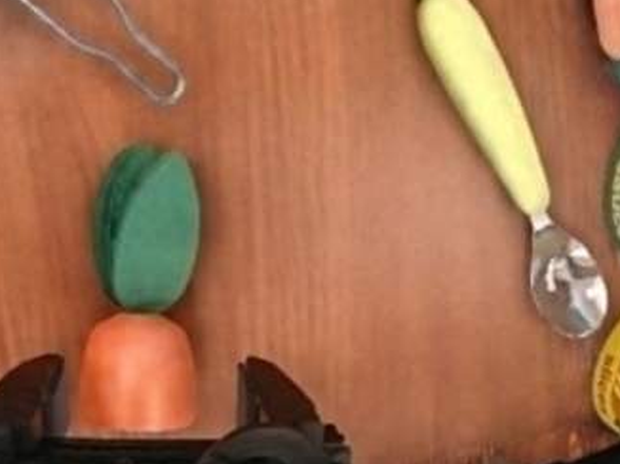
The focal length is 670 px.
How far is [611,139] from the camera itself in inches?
10.19

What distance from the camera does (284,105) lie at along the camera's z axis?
0.22 meters

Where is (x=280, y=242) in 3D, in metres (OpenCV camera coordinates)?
(-0.010, 0.004, 0.233)

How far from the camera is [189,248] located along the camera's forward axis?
21.2 centimetres

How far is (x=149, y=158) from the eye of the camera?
8.33 inches

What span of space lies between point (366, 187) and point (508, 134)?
54mm

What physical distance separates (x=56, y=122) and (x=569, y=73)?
0.19m

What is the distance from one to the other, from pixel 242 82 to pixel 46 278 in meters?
0.10

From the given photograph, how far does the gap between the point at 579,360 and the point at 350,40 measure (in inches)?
6.61

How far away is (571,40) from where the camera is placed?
24.6 cm

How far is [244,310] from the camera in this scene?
0.23m

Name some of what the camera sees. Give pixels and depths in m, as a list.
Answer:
- green handled spoon [577,303]: 0.258 m

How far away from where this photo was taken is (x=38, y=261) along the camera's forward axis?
0.21m

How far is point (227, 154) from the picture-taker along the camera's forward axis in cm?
22.3

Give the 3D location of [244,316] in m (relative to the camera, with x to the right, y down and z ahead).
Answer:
(-0.023, 0.030, 0.236)
